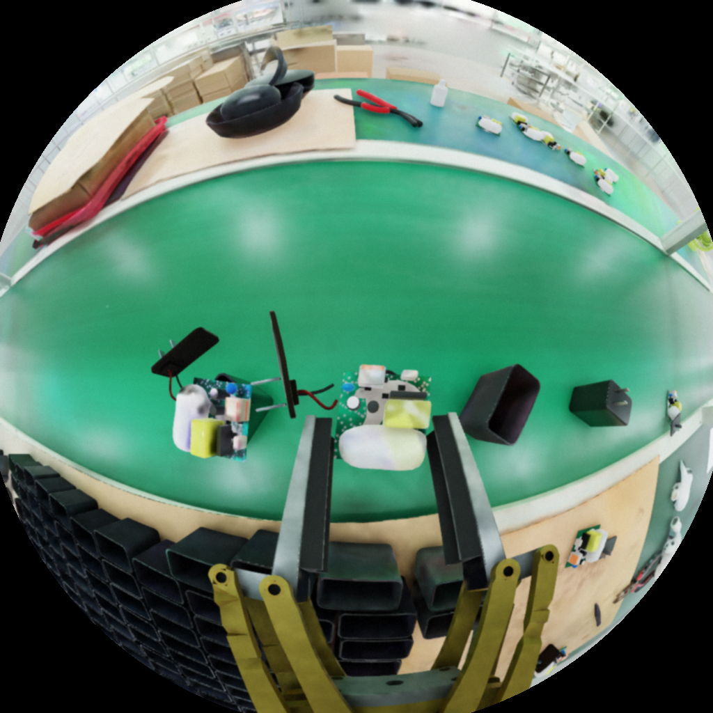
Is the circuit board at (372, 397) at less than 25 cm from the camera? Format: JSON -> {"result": true}
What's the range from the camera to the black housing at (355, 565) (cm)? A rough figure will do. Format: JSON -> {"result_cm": 13}
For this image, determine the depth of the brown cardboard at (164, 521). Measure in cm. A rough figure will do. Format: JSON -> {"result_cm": 16}
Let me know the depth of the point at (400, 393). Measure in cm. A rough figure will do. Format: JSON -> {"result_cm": 12}
